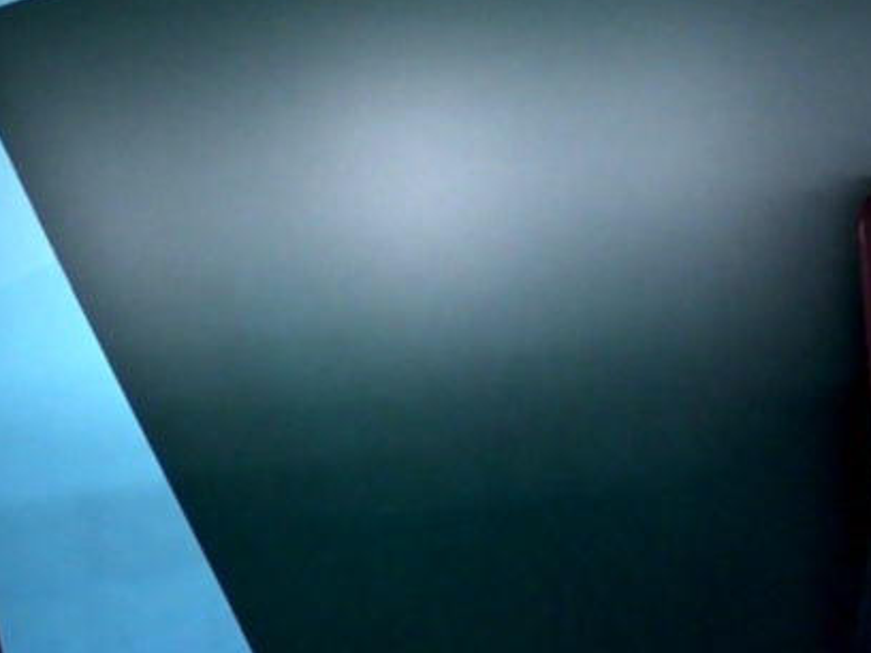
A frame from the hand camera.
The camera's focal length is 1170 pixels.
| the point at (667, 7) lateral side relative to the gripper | Right. |
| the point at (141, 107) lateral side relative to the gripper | Left. |
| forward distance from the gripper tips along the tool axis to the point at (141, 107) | 0.068 metres. |
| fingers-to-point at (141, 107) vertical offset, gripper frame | Up 0.024 metres. |
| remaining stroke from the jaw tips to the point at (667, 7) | 0.072 metres. |
